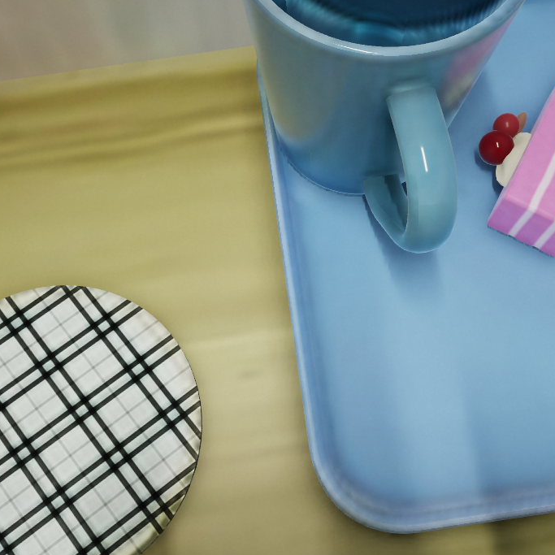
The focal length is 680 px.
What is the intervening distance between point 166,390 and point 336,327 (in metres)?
0.067

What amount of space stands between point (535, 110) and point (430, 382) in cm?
12.5

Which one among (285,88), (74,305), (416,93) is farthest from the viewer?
(74,305)

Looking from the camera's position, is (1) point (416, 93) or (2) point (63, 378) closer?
(1) point (416, 93)

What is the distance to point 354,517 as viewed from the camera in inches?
8.72

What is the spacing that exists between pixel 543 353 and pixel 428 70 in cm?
12.2

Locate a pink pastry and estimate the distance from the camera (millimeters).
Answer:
(533, 175), 242 millimeters

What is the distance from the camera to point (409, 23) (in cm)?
26.2

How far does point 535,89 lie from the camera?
284mm

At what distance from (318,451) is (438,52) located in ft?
0.436

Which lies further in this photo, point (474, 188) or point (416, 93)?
point (474, 188)

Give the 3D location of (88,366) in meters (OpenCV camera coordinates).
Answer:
(-0.070, 0.033, 0.250)

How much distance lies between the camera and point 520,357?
0.811 feet

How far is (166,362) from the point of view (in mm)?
250

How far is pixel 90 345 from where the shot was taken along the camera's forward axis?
25.3 centimetres

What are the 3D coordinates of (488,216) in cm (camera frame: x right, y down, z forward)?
(8.3, -2.4, 26.6)

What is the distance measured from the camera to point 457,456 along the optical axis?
0.775ft

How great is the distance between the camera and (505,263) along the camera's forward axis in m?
0.259
